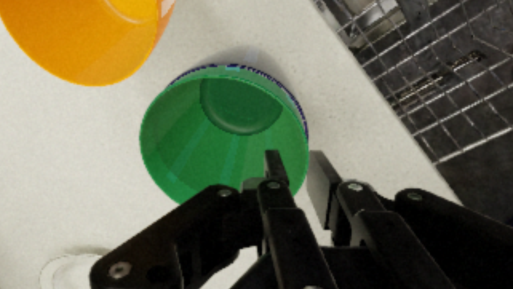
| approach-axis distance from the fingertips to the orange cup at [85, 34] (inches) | 1.7 |
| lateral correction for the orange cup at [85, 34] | left |
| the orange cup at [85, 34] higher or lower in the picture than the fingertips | higher |
